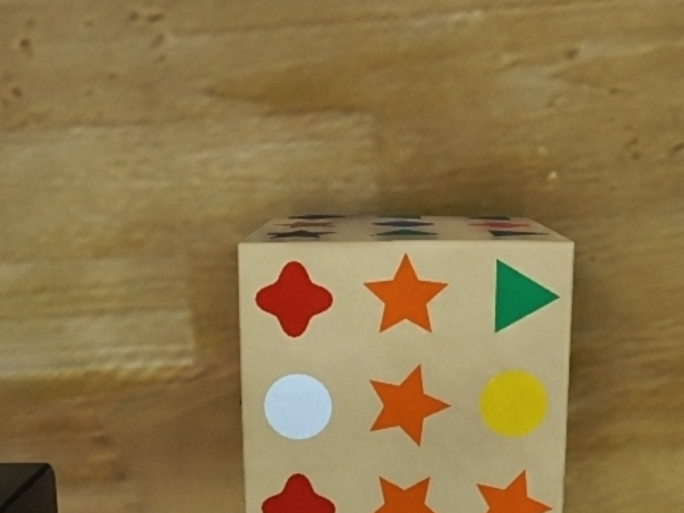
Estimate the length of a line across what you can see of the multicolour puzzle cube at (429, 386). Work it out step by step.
Physical span ≈ 5.6 cm
Edge pixels: (241, 386), (568, 386)
Apparent span = 568 - 241 = 327 px
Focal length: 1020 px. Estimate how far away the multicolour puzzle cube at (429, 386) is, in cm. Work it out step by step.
Depth = focal length * physical span / apparent span = 1020 * 5.6 / 327 = 17.5 cm
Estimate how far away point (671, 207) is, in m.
0.23
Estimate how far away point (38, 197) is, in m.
0.23
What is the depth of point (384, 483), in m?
0.18
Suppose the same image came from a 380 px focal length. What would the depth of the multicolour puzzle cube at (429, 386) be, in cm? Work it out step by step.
Depth = focal length * physical span / apparent span = 380 * 5.6 / 327 = 6.5 cm
